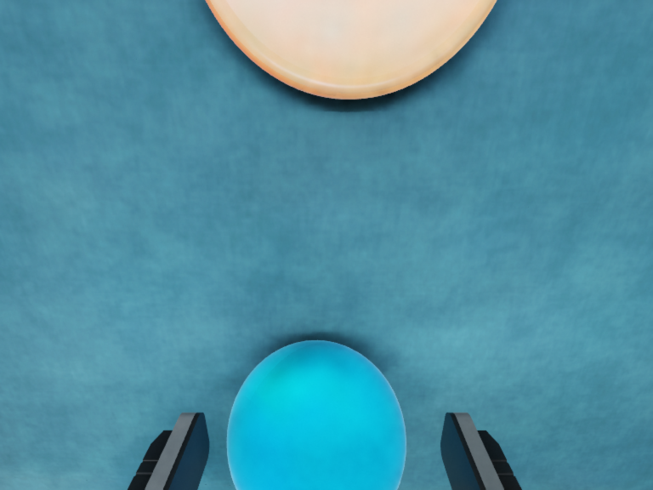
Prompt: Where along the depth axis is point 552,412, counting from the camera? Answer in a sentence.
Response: The estimated depth of point 552,412 from the camera is 16.9 cm.

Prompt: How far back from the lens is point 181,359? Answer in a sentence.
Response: The depth at point 181,359 is 15.0 cm.

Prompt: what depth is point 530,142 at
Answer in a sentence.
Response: The picture puts point 530,142 at a depth of 11.9 cm.

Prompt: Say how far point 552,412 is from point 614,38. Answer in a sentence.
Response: The straight-line distance between point 552,412 and point 614,38 is 16.0 cm.

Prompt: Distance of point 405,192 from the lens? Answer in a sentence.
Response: In this image, the depth of point 405,192 is roughly 12.5 cm.

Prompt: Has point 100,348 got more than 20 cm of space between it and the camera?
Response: No

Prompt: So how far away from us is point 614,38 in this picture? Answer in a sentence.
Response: Looking through the camera, point 614,38 is about 10.8 cm away.

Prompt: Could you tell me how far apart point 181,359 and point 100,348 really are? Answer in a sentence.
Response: The distance from point 181,359 to point 100,348 is 3.4 cm.

